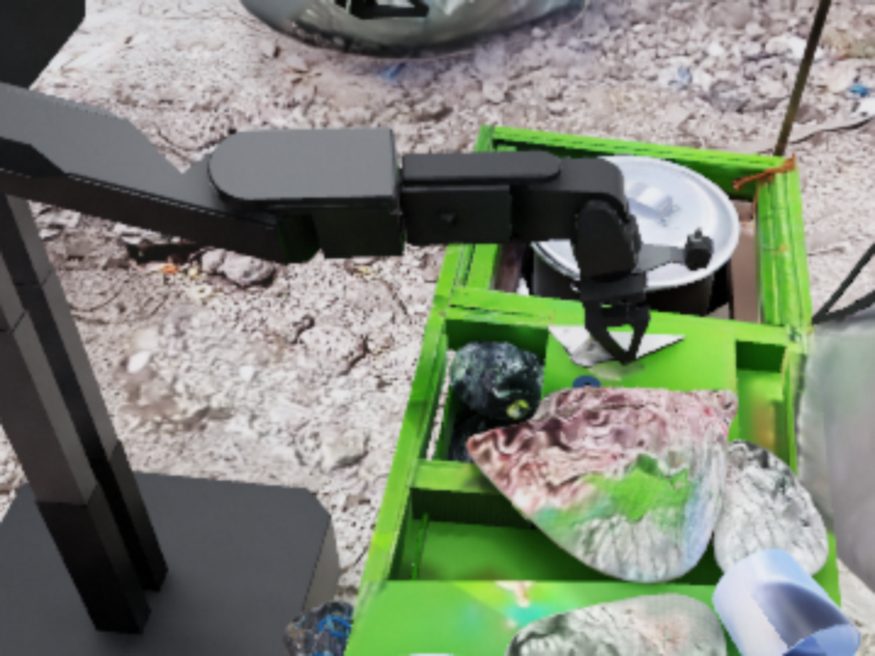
The crumpled red-white cloth at 588,462 width (metres)? 0.222 metres.
Need to know the nearer one: the crumpled red-white cloth at 588,462 or the light blue cup. The light blue cup.
